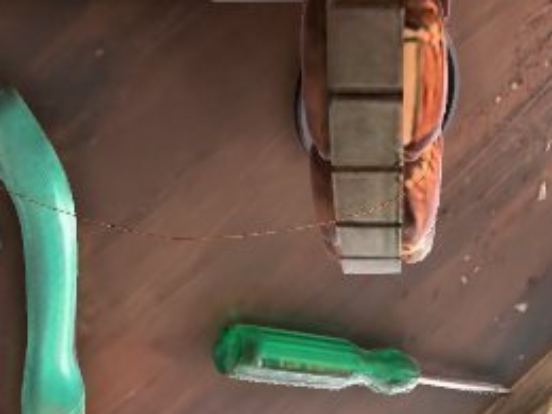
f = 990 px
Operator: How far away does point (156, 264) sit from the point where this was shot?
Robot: about 28.2 centimeters
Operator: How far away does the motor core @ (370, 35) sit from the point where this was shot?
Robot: about 15.3 centimeters
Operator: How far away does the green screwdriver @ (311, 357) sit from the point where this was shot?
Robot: about 30.2 centimeters
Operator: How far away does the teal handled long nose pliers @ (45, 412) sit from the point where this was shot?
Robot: about 26.7 centimeters
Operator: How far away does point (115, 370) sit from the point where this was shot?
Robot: about 28.8 centimeters
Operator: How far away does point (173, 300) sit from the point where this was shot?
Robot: about 28.8 centimeters
